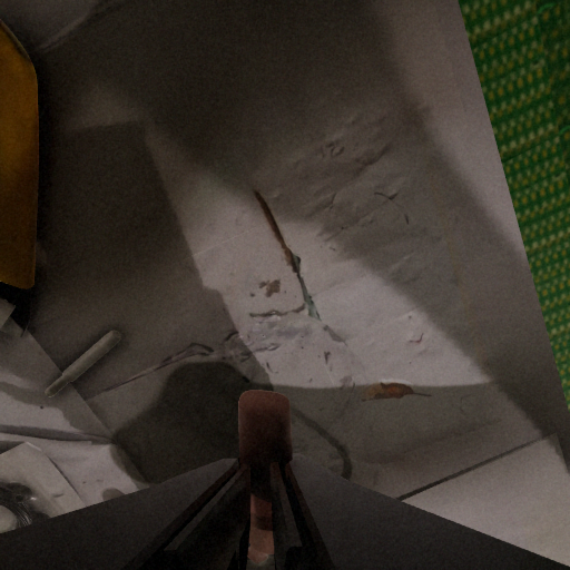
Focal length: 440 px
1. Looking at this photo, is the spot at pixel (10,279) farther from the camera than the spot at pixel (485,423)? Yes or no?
No.
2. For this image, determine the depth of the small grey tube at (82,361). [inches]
10.6 inches.
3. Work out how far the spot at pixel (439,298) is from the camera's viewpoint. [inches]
11.5 inches.
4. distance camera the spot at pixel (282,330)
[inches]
11.3 inches.
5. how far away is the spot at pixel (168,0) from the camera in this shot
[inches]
8.8 inches.
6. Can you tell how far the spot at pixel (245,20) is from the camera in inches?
9.0 inches.
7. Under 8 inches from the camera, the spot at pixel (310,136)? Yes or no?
No.
